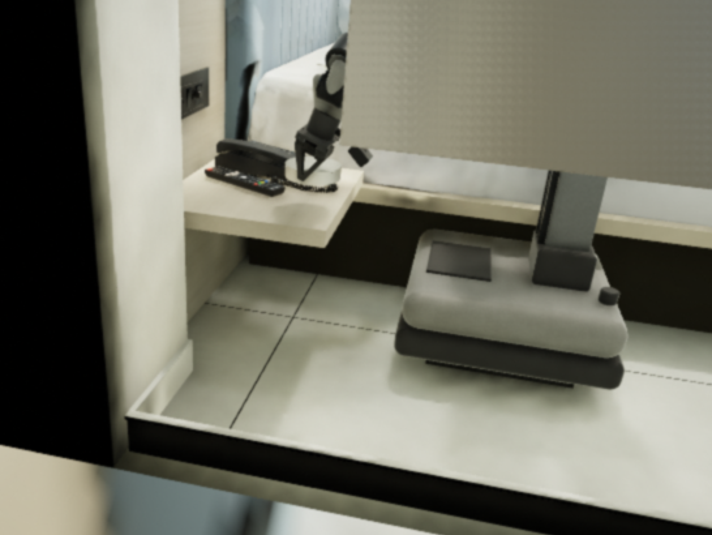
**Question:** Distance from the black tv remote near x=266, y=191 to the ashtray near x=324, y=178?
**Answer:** ~0.17 meters

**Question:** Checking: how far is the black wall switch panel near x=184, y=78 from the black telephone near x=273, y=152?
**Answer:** ~0.26 meters

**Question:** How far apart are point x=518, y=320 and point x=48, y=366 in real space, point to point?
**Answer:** ~0.91 meters

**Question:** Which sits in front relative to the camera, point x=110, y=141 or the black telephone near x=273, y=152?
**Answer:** Point x=110, y=141

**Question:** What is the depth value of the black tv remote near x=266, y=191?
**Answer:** ~1.46 meters

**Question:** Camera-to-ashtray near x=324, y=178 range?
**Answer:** ~1.35 meters

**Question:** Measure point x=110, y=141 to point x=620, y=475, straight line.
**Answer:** ~1.08 meters

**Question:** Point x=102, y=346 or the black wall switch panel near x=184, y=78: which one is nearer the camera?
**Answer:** Point x=102, y=346

